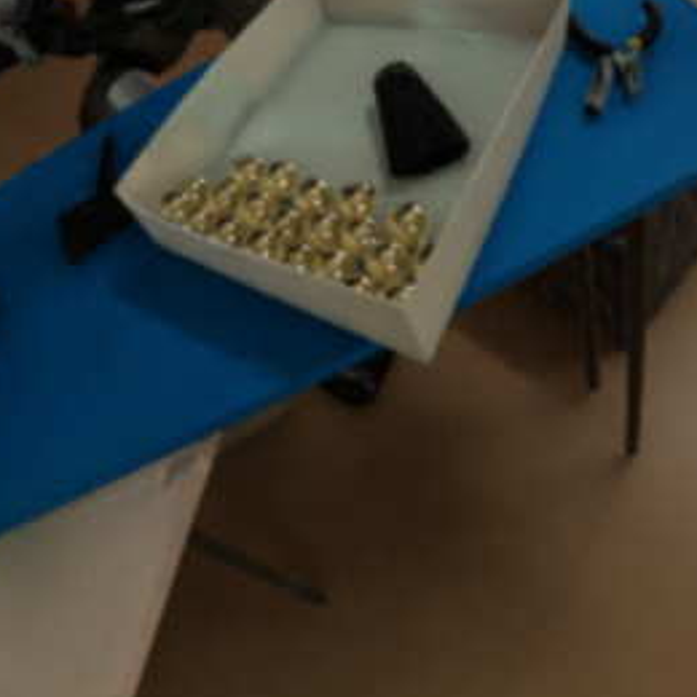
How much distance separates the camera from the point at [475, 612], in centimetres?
111.9
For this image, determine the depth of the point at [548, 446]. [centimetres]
120.3
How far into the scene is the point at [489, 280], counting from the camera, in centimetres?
51.9
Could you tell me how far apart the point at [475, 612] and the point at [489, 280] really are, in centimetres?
75.7
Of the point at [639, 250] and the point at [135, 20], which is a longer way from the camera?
point at [639, 250]
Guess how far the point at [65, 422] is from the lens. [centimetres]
58.2
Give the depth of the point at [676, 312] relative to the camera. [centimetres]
122.7
